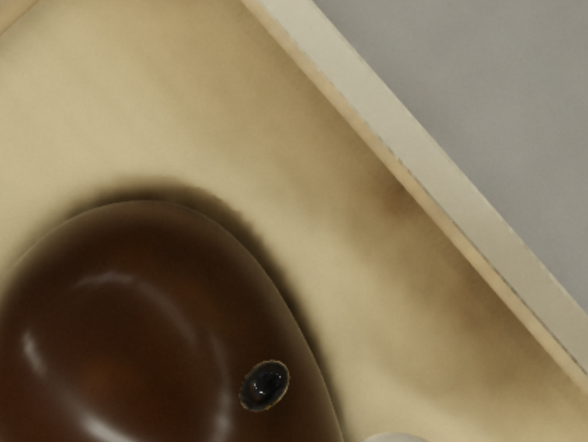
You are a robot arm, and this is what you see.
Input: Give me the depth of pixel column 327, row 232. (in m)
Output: 0.210
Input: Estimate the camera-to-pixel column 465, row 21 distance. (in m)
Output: 0.212
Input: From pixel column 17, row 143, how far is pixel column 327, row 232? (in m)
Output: 0.045
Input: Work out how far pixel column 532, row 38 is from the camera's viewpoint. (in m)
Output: 0.213
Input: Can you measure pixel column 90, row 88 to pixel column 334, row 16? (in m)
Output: 0.036
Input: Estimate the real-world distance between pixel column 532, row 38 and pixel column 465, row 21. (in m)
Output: 0.010
